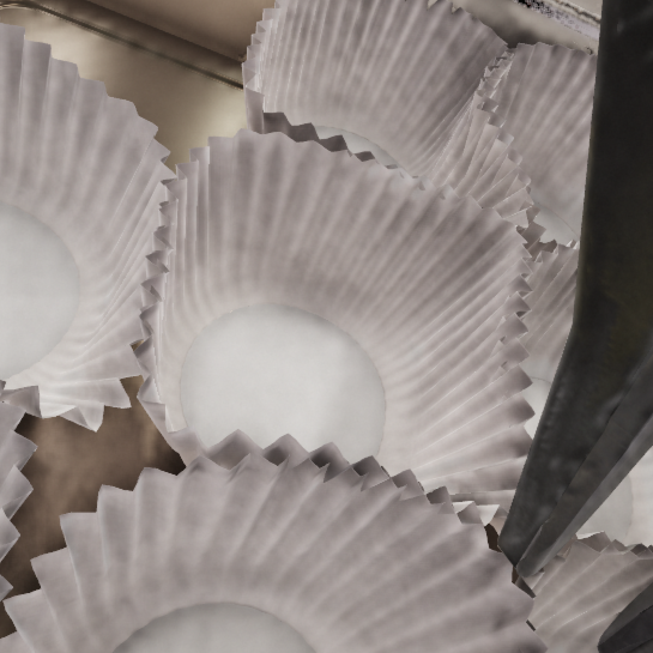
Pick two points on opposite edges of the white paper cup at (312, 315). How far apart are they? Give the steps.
Physical span ≈ 5.6 cm
Edge pixels: (146, 280), (524, 360)
Span in pixels = sqrt((524 - 146)^2 + (360 - 280)^2) = 386 px
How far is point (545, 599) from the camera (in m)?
0.099
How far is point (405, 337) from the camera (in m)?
0.134
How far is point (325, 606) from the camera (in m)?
0.103
